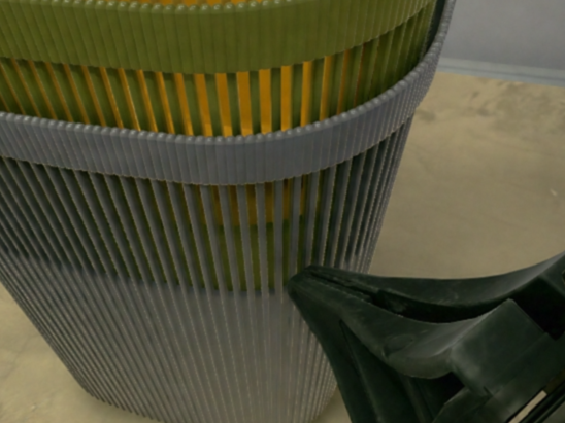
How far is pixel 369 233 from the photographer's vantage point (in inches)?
11.15

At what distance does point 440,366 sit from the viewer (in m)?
0.145

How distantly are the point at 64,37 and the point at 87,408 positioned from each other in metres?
0.347

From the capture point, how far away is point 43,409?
17.87 inches

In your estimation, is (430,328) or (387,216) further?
(387,216)

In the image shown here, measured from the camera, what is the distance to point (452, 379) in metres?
0.170

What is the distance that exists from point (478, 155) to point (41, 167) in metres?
0.458

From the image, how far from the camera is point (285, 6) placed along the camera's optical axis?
158mm

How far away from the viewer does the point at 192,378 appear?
358mm

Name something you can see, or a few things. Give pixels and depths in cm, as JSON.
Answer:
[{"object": "grey container", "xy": [113, 357], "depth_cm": 36.4}]

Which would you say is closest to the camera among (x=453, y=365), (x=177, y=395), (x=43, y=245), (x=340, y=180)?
(x=453, y=365)

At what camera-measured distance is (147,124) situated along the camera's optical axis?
0.198 metres

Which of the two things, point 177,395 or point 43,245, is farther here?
point 177,395

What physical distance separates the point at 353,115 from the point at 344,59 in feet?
0.055

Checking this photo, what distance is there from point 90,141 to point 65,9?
48mm

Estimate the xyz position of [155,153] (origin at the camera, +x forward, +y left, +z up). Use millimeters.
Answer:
(198, 38, 17)

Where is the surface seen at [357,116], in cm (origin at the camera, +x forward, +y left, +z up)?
(19.8, -2.2, 2.8)

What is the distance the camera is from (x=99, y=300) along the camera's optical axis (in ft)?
0.994
